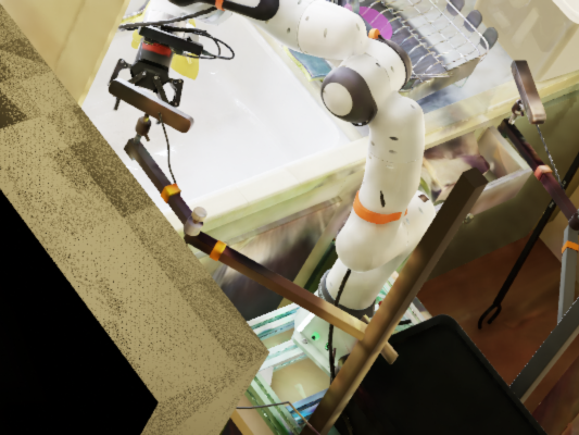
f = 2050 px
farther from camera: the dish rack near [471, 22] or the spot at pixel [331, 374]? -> the dish rack near [471, 22]
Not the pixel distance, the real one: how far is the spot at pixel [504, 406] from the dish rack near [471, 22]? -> 3.6 ft
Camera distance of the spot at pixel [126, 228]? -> 7.3 ft
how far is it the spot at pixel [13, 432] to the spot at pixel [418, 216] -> 6.5 ft
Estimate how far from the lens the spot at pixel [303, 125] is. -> 15.6 ft
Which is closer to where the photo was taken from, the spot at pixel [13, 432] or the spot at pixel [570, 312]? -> the spot at pixel [13, 432]
